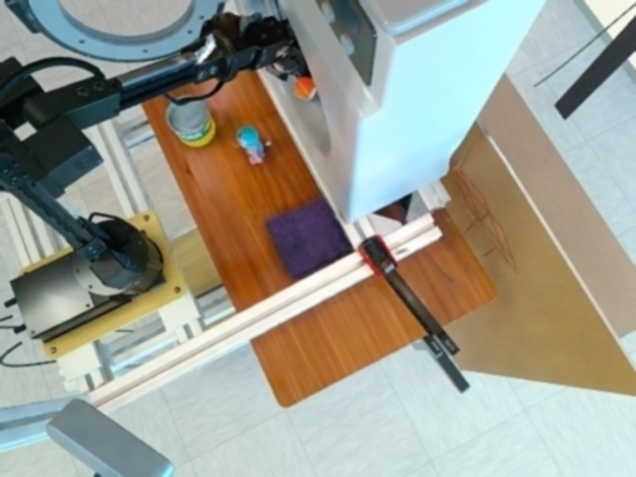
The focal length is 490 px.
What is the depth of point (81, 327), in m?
0.698
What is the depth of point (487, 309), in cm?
94.3
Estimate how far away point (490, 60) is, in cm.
40.3
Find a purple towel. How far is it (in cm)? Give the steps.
Position in the image: (301, 244)
Opposite edges: (278, 252), (337, 222)
Size in pixels = √((337 − 278)² + (252 − 222)²) = 66 px
True size ≈ 10.3 cm
Distance from the camera = focal length × true size ÷ size in pixels = 490 × 10.3 ÷ 66 = 76.5 cm
